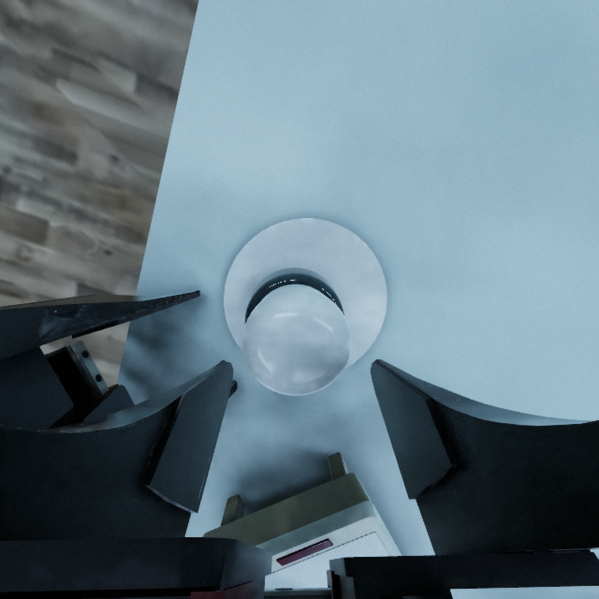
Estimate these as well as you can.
* **deeper of pixel (x=440, y=468) and pixel (x=35, y=125):** Pixel (x=35, y=125)
* **depth excess of pixel (x=21, y=235) over pixel (x=594, y=282):** 0.66 metres
* **pixel (x=128, y=90) z distance from camera:** 0.79 metres
* **more distant: pixel (x=110, y=290) or pixel (x=103, y=419):** Pixel (x=110, y=290)
